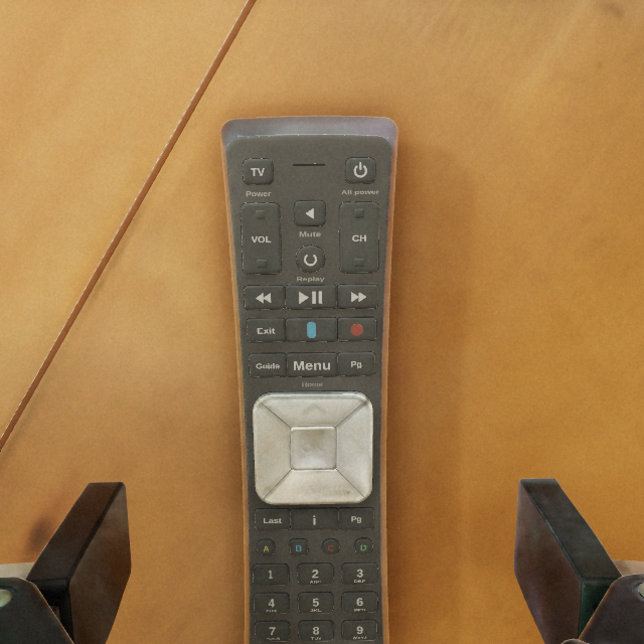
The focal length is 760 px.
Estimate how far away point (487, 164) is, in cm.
22.2
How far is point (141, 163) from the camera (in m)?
0.222
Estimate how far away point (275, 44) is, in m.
0.214
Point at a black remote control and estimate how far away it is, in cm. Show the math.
Pixel: (296, 372)
Edge pixels: (238, 379), (387, 379)
Apparent size = 387 - 238 = 149 px
Physical size ~ 4.1 cm
Distance from the camera = focal length * physical size / apparent size = 760 * 4.1 / 149 = 20.9 cm
